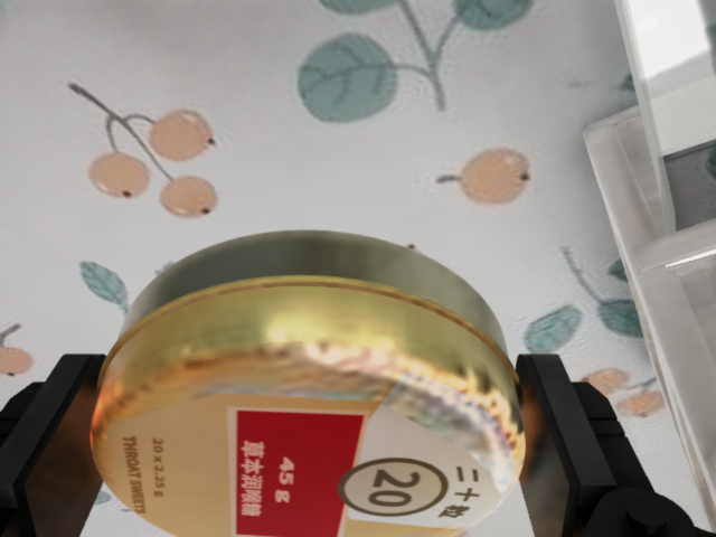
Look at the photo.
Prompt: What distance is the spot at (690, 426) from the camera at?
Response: 163 millimeters

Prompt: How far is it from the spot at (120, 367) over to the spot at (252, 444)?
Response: 24 millimeters

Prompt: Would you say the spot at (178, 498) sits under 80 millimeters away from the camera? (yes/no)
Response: no

